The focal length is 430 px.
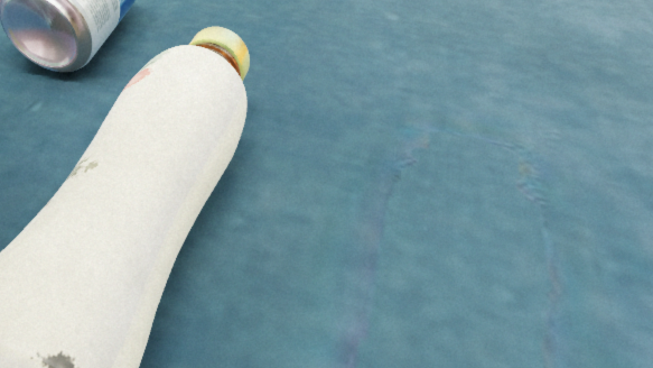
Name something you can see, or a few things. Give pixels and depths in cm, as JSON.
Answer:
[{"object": "white bottle", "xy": [49, 322], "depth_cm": 10.7}]

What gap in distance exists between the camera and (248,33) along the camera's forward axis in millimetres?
367

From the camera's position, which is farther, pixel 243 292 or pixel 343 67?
pixel 343 67

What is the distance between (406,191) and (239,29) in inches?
8.12

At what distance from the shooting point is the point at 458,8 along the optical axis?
459mm

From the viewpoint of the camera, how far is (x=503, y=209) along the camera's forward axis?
0.27 metres

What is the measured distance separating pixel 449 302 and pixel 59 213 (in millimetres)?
176

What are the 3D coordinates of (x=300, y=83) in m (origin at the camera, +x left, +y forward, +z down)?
(0.022, 0.327, -0.072)

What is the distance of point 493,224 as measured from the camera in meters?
0.26

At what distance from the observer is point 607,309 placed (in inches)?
9.26

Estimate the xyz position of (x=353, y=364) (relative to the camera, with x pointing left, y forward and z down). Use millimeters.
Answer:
(-10, 186, 77)

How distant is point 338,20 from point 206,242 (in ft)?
0.88

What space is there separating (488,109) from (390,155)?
0.321ft

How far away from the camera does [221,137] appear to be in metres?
0.20

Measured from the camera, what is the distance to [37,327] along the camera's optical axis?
0.343 feet

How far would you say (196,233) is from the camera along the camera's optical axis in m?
0.21

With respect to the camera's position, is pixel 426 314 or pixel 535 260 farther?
pixel 535 260

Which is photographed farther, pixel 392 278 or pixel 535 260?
pixel 535 260
